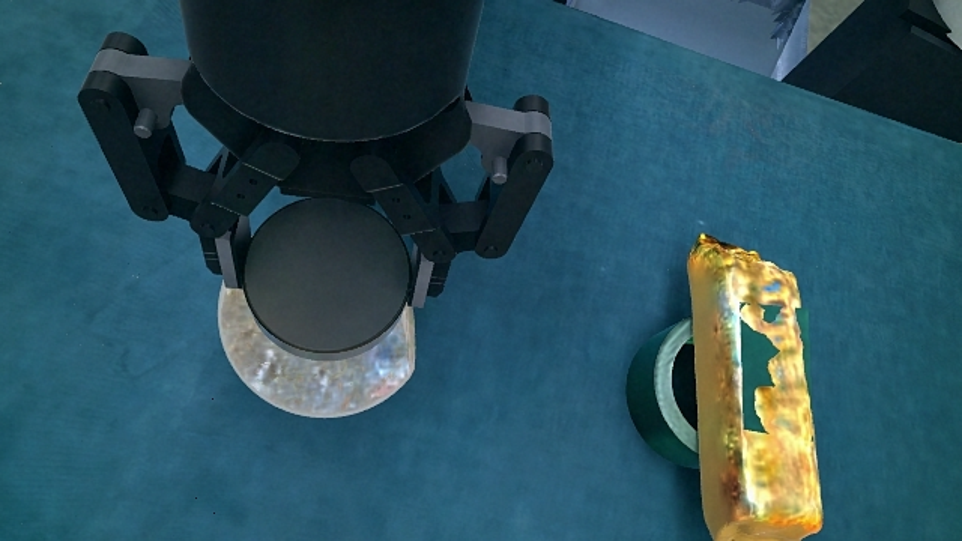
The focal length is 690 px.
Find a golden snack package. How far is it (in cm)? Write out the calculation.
Position in the image: (744, 504)
Edge pixels: (696, 391), (806, 384)
Size in pixels = sqrt((806 - 696)^2 + (391 - 384)^2) = 110 px
True size: about 6.2 cm
Depth = focal length * true size / size in pixels = 690 * 6.2 / 110 = 38.9 cm
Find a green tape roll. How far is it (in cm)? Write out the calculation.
Position in the image: (662, 424)
Edge pixels: (658, 333), (664, 458)
Size in pixels = sqrt((664 - 658)^2 + (458 - 333)^2) = 125 px
True size: about 8.3 cm
Depth = focal length * true size / size in pixels = 690 * 8.3 / 125 = 45.8 cm
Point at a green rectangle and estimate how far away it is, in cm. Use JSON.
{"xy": [752, 349], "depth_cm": 40.0}
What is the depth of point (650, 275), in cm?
50.8
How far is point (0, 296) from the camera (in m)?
0.414
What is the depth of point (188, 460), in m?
0.406
